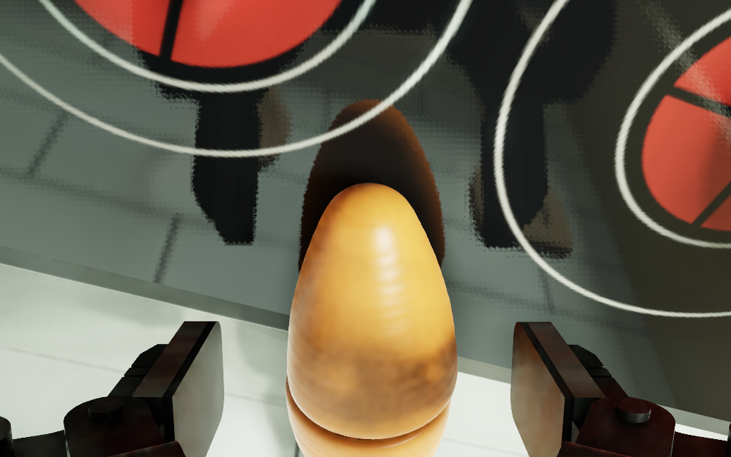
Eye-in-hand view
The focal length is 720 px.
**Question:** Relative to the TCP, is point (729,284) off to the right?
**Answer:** Yes

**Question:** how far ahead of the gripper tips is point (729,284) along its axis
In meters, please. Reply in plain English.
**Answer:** The approach-axis offset between the TCP and point (729,284) is 0.016 m.

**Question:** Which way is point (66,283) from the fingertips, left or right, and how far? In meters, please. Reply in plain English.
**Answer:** Centering the tool tip on point (66,283) calls for a sideways translation of 0.072 m to the left.

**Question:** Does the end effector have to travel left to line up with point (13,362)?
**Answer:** Yes

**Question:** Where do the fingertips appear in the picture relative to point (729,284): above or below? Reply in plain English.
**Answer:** In the picture, the fingertips are below point (729,284).

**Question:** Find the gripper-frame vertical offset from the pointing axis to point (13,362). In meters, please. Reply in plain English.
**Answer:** The up/down move of the end effector in its own frame that lines it up with point (13,362) is 0.013 m down.

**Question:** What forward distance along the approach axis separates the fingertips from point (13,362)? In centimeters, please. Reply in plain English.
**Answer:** The approach-axis offset between the TCP and point (13,362) is 3.2 cm.

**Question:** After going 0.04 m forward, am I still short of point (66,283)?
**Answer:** No

